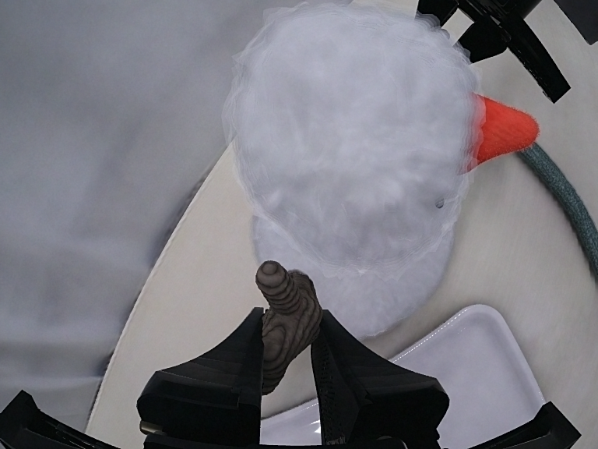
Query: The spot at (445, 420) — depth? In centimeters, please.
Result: About 16.5 cm.
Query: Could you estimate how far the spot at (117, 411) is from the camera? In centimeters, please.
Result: About 24.3 cm.
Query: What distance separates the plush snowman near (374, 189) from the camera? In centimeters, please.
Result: About 6.1 cm.
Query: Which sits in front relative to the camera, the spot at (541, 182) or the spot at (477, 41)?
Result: The spot at (477, 41).
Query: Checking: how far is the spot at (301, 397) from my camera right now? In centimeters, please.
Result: About 20.9 cm.
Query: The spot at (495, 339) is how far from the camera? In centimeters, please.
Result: About 17.6 cm.
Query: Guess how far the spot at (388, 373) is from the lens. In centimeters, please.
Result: About 5.9 cm.
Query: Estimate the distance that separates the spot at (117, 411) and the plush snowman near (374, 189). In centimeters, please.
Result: About 41.0 cm.
